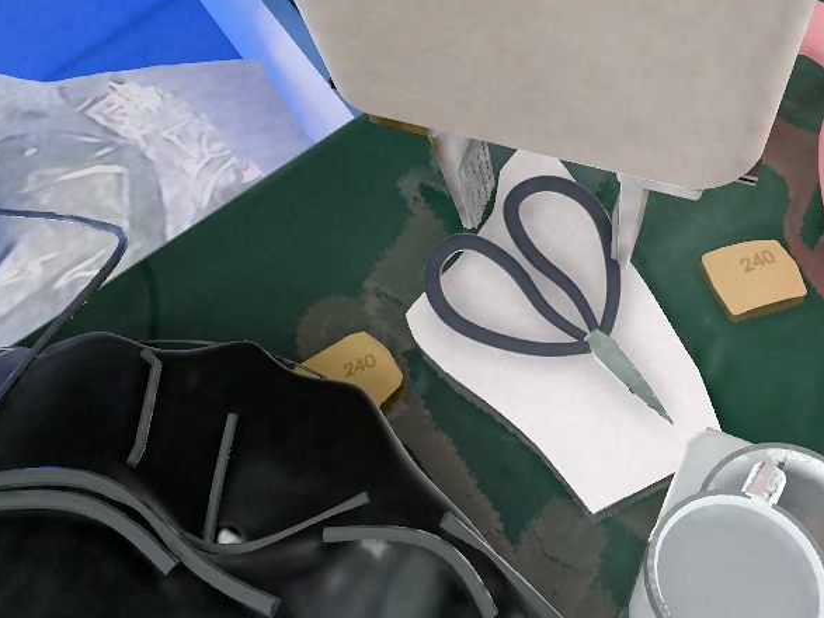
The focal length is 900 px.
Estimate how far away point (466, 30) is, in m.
0.245
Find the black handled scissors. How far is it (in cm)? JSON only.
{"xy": [622, 367], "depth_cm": 35.0}
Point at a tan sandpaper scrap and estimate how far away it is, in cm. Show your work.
Pixel: (758, 284)
Endpoints: (713, 285), (795, 262)
Size in pixels = sqrt((795 - 713)**2 + (285 - 262)**2) = 85 px
Physical size ~ 3.5 cm
Depth = focal length * physical size / size in pixels = 900 * 3.5 / 85 = 37.1 cm
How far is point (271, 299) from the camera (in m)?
0.423
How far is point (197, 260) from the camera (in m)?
0.441
